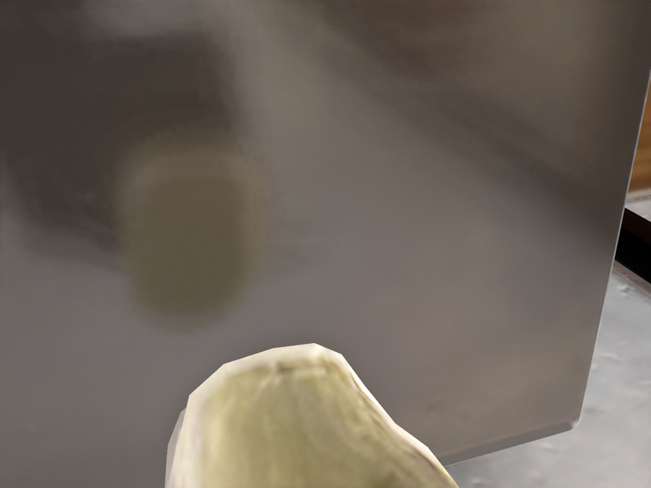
point (561, 120) z-depth ... 15 centimetres
point (569, 60) observed depth ... 15 centimetres
point (636, 48) depth ... 15 centimetres
camera proximity point (194, 242) vs point (418, 277) ... point (194, 242)
straight-line distance point (418, 277) to point (569, 60) ... 6 centimetres
point (233, 302) camera distance ... 15 centimetres
point (194, 242) / point (636, 48) distance ... 11 centimetres
point (480, 101) z distance from camera ... 15 centimetres
